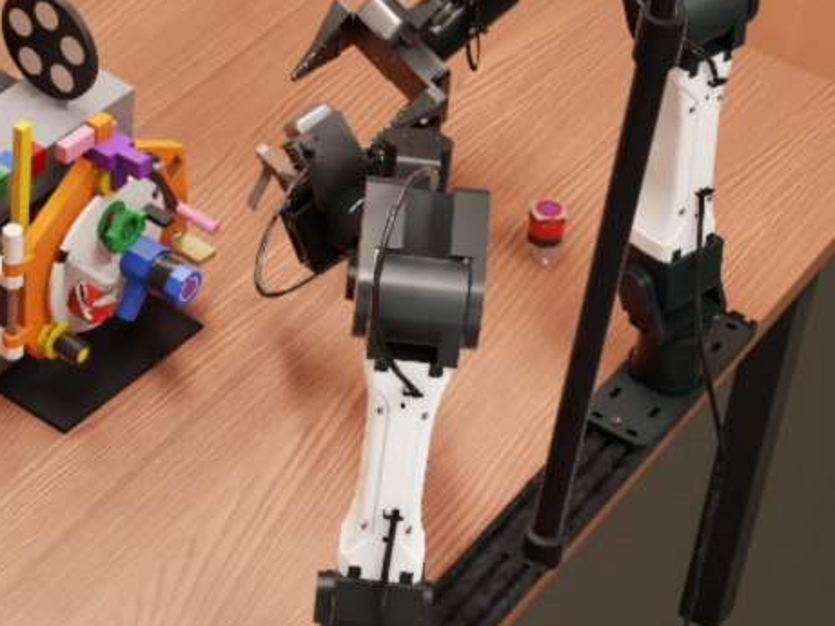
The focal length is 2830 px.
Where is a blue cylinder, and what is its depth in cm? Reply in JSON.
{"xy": [173, 278], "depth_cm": 245.8}
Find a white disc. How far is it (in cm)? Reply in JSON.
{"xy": [138, 213], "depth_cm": 243.4}
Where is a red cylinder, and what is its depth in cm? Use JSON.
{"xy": [547, 231], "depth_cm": 265.2}
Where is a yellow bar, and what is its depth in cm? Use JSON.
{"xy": [22, 164], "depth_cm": 233.1}
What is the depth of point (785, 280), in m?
2.690
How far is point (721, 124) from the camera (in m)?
2.863
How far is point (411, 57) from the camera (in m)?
2.485
